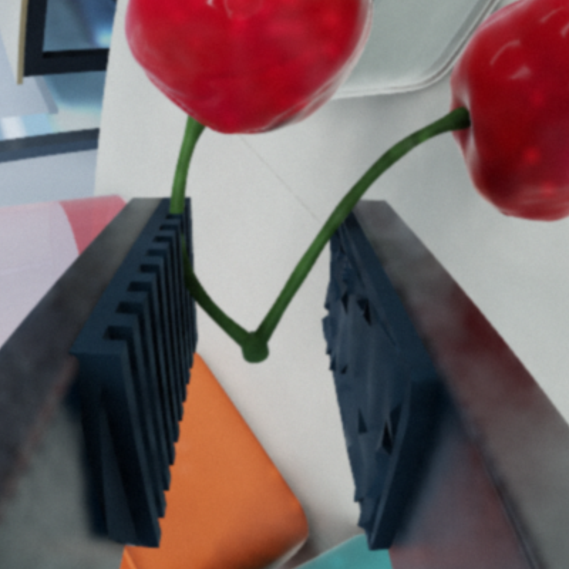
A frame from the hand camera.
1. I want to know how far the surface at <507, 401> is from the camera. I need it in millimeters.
31 mm
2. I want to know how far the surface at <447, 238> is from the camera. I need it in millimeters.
225 mm
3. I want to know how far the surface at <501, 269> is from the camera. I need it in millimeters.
205 mm
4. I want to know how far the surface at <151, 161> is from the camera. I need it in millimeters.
471 mm
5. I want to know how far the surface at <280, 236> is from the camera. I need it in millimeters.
329 mm
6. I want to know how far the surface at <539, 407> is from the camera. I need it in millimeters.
30 mm
